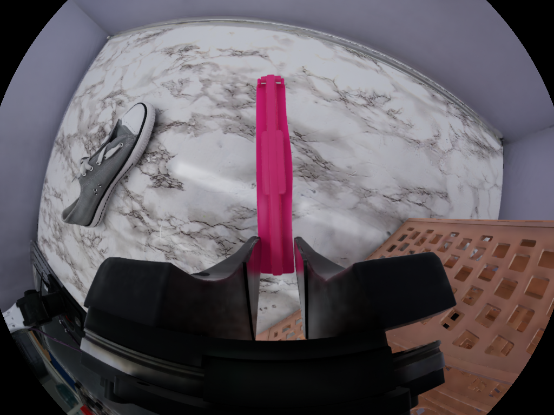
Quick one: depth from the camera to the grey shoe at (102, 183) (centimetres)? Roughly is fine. Close to 24cm.
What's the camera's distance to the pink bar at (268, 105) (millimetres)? About 143mm.
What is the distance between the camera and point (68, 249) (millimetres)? Estimated at 294mm.
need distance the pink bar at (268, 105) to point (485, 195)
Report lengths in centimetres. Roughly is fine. Best guess: 41cm.
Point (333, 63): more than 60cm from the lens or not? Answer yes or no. no
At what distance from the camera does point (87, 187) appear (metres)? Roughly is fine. About 0.23m.
